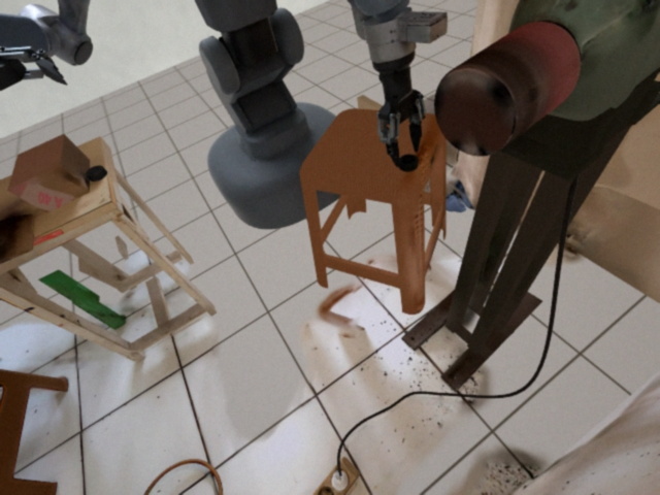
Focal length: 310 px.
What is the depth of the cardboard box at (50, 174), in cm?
68.7
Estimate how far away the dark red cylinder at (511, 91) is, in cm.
25.5
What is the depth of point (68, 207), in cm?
68.3
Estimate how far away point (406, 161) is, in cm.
65.1
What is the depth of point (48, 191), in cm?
66.6
